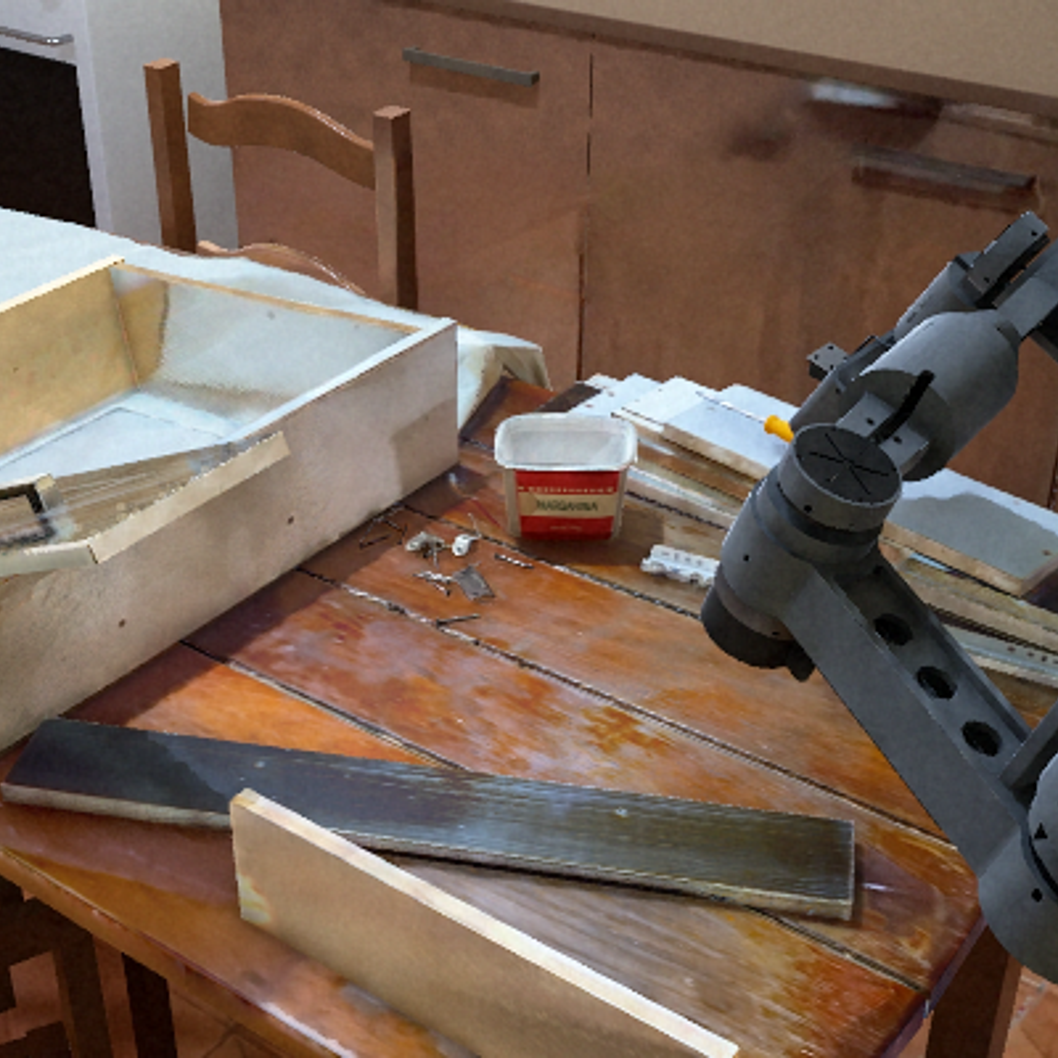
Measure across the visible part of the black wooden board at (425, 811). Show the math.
Physical size ≈ 59.0 cm
Endpoints: (18, 755), (853, 870)
Size in the image = √((853 - 18)² + (870 - 755)²) = 843 px
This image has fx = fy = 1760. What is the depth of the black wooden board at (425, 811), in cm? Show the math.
Depth = focal length · physical size / size in the image = 1760 · 59.0 / 843 = 123.2 cm
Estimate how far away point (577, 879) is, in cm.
117.3
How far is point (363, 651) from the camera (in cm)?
140.6
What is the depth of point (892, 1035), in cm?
105.3
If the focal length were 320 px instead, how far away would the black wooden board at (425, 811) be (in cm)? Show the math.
Depth = focal length · physical size / size in the image = 320 · 59.0 / 843 = 22.4 cm
